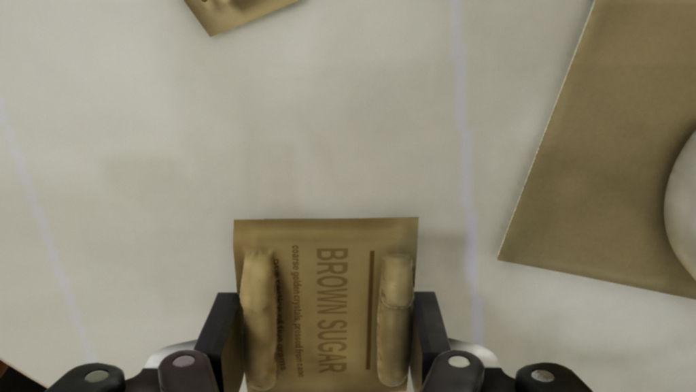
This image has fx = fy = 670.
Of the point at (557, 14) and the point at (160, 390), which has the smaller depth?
The point at (160, 390).
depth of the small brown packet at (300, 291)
196 mm.
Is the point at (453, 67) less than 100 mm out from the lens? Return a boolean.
False
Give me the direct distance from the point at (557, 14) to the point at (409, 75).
47 mm.
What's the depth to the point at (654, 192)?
225 mm.
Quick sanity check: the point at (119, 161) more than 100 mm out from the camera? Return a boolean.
True
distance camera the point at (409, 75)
209 mm.
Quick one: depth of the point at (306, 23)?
202 mm.
